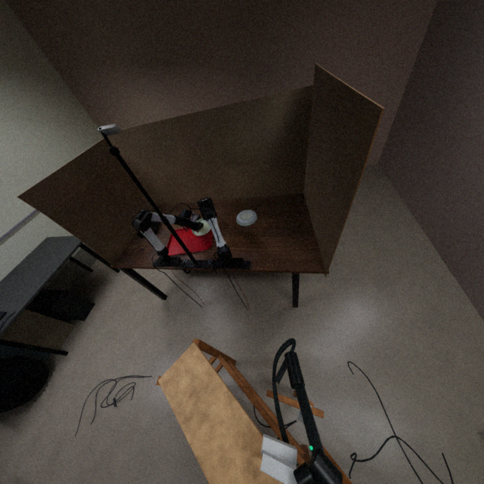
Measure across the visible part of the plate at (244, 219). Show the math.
Physical size: about 17.4 cm
Edges: (236, 217), (256, 217)
Size in the image = 256 - 236 = 20 px
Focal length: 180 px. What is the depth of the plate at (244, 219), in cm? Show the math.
Distance = focal length * physical size / size in the image = 180 * 17.4 / 20 = 156.6 cm
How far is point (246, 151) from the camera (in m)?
1.423
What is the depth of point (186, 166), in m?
1.603
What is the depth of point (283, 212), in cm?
152.6
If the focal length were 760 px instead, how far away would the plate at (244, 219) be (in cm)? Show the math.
Distance = focal length * physical size / size in the image = 760 * 17.4 / 20 = 661.2 cm
